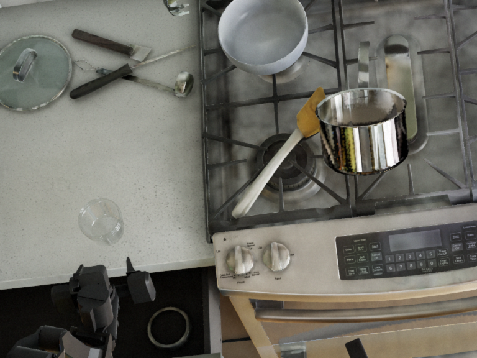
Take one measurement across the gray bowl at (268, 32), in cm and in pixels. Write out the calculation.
True size ≈ 18.0 cm
Edge pixels: (218, 37), (307, 37)
Apparent size = 307 − 218 = 89 px
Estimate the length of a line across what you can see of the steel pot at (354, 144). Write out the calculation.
True size ≈ 16.8 cm
Edge pixels: (316, 116), (406, 101)
Apparent size = √((406 − 316)² + (116 − 101)²) = 91 px
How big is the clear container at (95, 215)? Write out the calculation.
True size ≈ 9.4 cm
Edge pixels: (88, 202), (116, 242)
Apparent size = √((116 − 88)² + (242 − 202)²) = 49 px
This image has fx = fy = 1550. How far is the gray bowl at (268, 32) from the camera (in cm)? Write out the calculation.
Depth = focal length × true size ÷ apparent size = 1550 × 18.0 ÷ 89 = 313.5 cm
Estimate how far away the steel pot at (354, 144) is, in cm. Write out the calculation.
Depth = focal length × true size ÷ apparent size = 1550 × 16.8 ÷ 91 = 286.2 cm
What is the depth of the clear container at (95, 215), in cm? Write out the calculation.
Depth = focal length × true size ÷ apparent size = 1550 × 9.4 ÷ 49 = 297.3 cm
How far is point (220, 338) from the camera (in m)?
3.060
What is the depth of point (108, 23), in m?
3.208
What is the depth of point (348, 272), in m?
2.879
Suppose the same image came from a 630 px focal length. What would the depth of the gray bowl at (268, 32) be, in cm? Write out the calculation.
Depth = focal length × true size ÷ apparent size = 630 × 18.0 ÷ 89 = 127.4 cm
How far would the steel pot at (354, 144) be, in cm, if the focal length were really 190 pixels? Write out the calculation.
Depth = focal length × true size ÷ apparent size = 190 × 16.8 ÷ 91 = 35.1 cm
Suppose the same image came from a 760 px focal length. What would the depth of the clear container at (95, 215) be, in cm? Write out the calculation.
Depth = focal length × true size ÷ apparent size = 760 × 9.4 ÷ 49 = 145.8 cm
